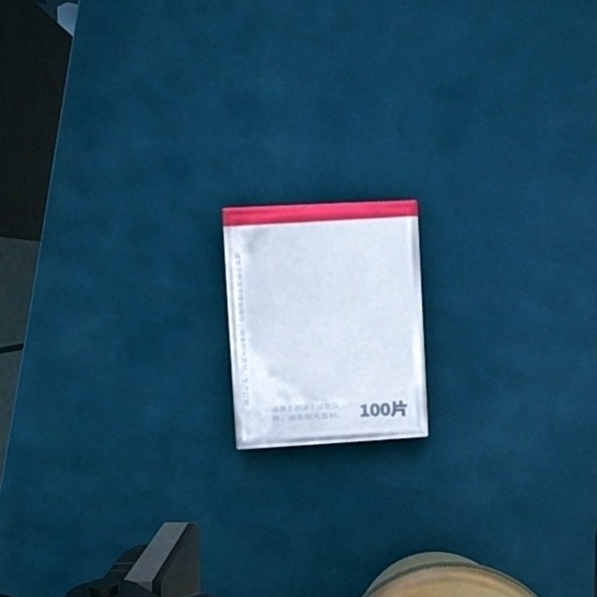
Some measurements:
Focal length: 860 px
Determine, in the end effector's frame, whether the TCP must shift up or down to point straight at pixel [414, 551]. down
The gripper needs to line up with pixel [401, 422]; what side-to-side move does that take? right 0.007 m
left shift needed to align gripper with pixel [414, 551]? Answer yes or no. no
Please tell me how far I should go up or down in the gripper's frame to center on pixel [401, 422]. up 0.011 m
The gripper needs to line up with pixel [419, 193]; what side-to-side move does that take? right 0.014 m
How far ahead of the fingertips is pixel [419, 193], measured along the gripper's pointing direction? about 0.124 m
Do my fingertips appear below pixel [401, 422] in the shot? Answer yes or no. yes
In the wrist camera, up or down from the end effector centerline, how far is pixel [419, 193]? up 0.090 m
